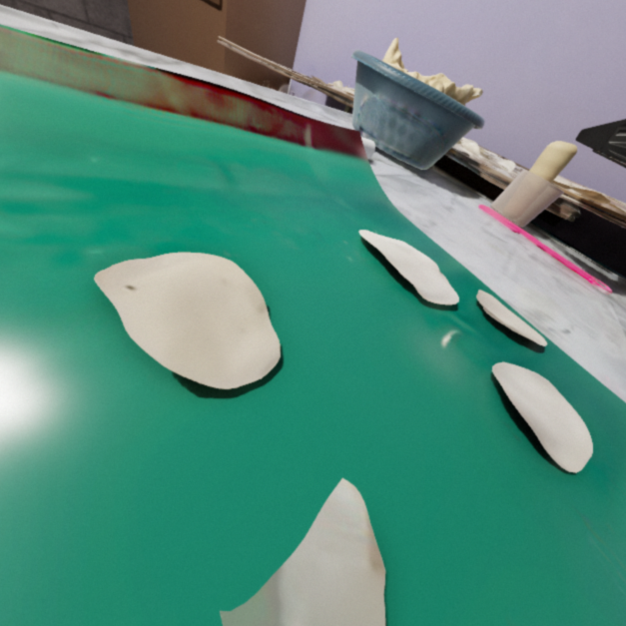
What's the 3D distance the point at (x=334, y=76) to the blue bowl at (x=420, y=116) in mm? approximately 1140 millimeters
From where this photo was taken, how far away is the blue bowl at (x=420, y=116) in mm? approximately 308 millimeters
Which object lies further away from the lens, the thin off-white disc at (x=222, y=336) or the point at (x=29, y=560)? the thin off-white disc at (x=222, y=336)
